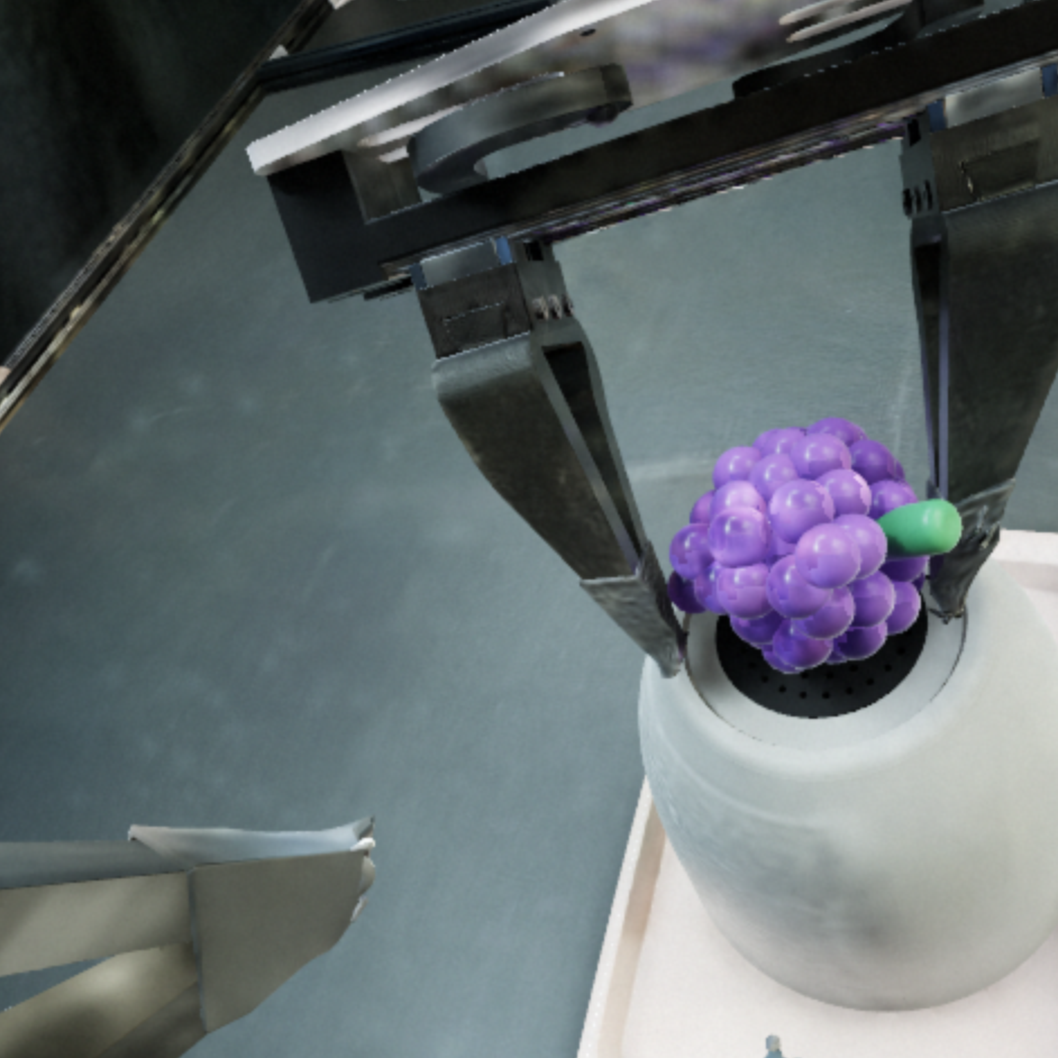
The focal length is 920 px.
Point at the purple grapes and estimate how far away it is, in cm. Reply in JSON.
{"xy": [798, 506], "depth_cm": 16.4}
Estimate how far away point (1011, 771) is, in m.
0.20
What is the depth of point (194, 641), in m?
0.46
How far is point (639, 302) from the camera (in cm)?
49.0
